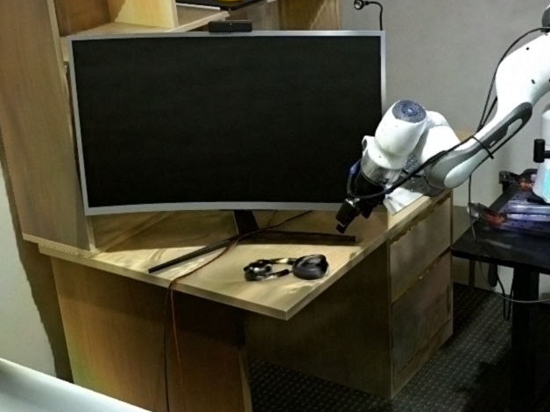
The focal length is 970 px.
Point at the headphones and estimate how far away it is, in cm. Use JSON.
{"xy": [315, 268], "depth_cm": 224.1}
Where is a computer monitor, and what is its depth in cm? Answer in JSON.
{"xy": [253, 136], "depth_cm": 228.7}
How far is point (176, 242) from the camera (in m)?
2.46
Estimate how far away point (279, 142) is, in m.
2.29
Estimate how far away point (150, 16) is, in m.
2.55
